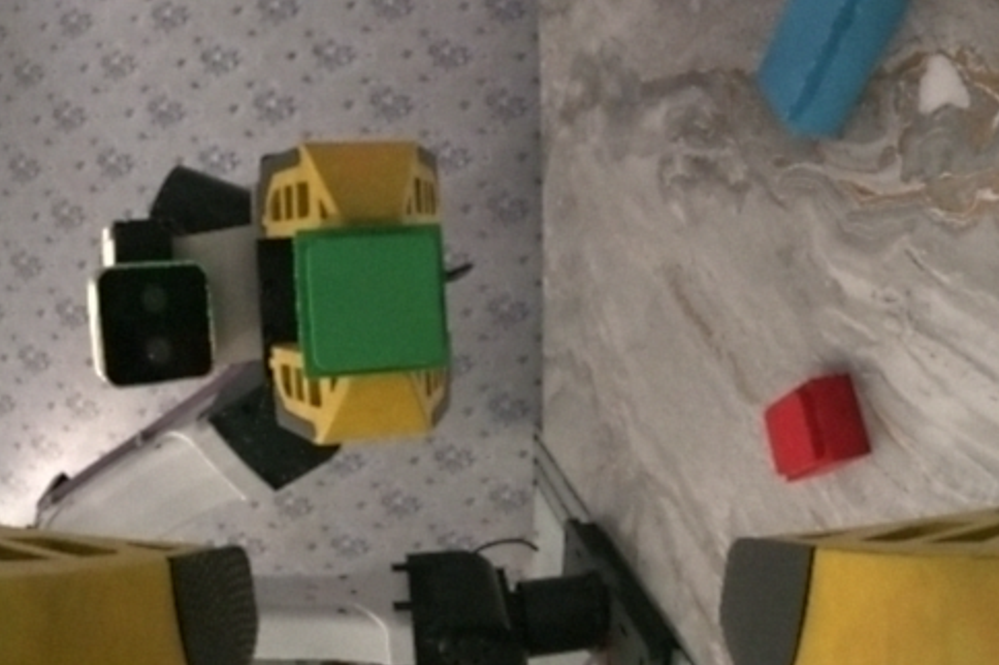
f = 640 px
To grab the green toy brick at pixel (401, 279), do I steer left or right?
Left for the green toy brick at pixel (401, 279).
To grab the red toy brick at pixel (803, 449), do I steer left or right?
Right for the red toy brick at pixel (803, 449).
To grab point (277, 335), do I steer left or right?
Left for point (277, 335).
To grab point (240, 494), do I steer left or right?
Left for point (240, 494).
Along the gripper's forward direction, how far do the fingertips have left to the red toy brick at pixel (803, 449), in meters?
About 0.117 m.
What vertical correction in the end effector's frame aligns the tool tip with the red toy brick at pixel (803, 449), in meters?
Move 0.024 m down.
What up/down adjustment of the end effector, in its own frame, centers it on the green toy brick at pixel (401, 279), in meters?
The gripper should go 0.039 m up.
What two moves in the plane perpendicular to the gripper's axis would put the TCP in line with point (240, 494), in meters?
It's 0.132 m left and 0.091 m down in the gripper's frame.
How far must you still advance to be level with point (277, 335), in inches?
It's 5.7 in.
